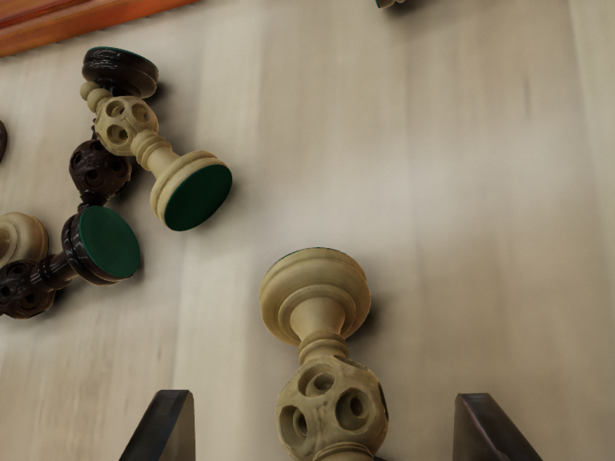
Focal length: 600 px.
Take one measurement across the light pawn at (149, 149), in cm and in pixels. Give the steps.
Actual size ≈ 6.8 cm
Edges: (83, 83), (213, 213)
Size in the image = √((213 - 83)² + (213 - 83)²) = 184 px
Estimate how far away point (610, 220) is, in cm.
15.8
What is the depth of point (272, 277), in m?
0.161
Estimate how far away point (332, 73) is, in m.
0.207
